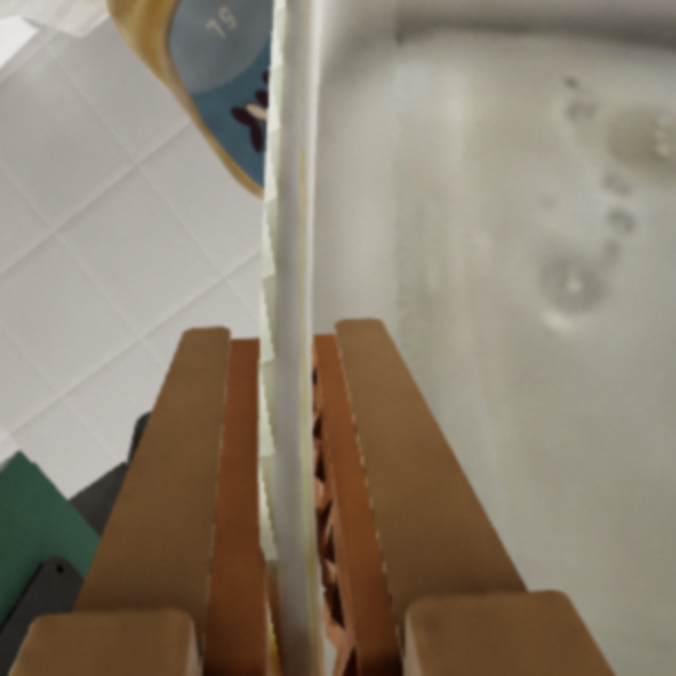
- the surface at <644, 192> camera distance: 16 cm
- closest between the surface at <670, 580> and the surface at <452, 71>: The surface at <670, 580>
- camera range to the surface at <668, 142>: 16 cm
